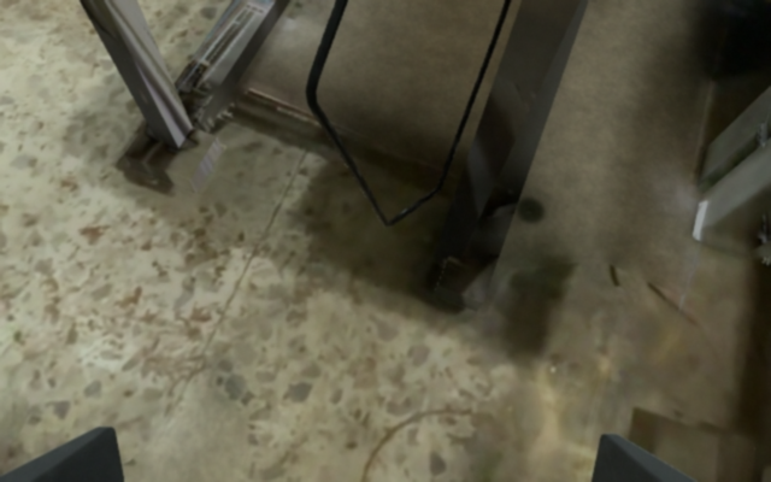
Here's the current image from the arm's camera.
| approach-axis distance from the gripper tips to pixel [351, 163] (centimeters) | 35.4 |
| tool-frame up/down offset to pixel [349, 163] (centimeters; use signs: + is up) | -3.2 |
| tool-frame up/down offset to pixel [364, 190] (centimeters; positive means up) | -6.8 |
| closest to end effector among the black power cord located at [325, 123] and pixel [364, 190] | black power cord |
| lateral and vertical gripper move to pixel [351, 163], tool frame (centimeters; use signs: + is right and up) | (-1.9, -3.2) |
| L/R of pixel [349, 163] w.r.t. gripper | left |
